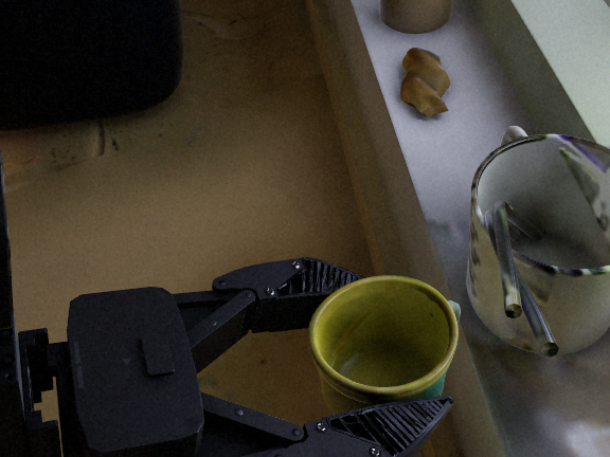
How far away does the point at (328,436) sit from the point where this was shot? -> 30.0 cm
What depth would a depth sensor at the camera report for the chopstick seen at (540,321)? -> 23.5 cm
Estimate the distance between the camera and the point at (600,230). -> 42.9 cm
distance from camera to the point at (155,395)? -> 28.4 cm
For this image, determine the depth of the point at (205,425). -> 30.4 cm
